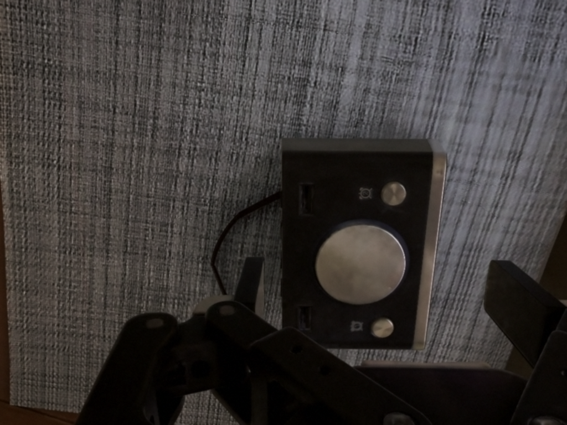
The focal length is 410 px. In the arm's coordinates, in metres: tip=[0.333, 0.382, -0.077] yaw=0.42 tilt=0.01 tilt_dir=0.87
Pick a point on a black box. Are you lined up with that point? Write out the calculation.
Black box: pixel (361, 274)
Where the gripper would land: (365, 258)
Offset right in the image: about -0.001 m
Offset up in the image: about -0.008 m
Image right, in the arm's axes = (cos(yaw), sin(yaw)) = (cos(0.42), sin(0.42)) = (0.913, 0.408)
Image up, in the arm's axes = (-sin(yaw), cos(yaw)) = (-0.408, 0.913)
Move = offset right * image right + offset up * image up = -0.001 * (0.913, 0.408) + (-0.008) * (-0.408, 0.913) = (0.002, -0.008) m
New position = tip + move = (0.333, 0.382) + (0.002, -0.008) = (0.335, 0.374) m
Distance to move = sqrt(0.002^2 + (-0.008)^2) = 0.008 m
Lined up (within 0.02 m)? 0.008 < 0.02, so yes
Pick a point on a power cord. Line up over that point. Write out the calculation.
Power cord: pixel (267, 201)
Where the gripper would land: (365, 258)
Offset right in the image: about -0.047 m
Offset up in the image: about 0.008 m
Image right, in the arm's axes = (cos(yaw), sin(yaw)) = (cos(0.42), sin(0.42)) = (0.913, 0.408)
Image up, in the arm's axes = (-sin(yaw), cos(yaw)) = (-0.408, 0.913)
Move = offset right * image right + offset up * image up = -0.047 * (0.913, 0.408) + 0.008 * (-0.408, 0.913) = (-0.046, -0.012) m
New position = tip + move = (0.333, 0.382) + (-0.046, -0.012) = (0.287, 0.370) m
Distance to move = sqrt((-0.046)^2 + (-0.012)^2) = 0.048 m
Lined up already (within 0.02 m)? 0.048 >= 0.02, so no
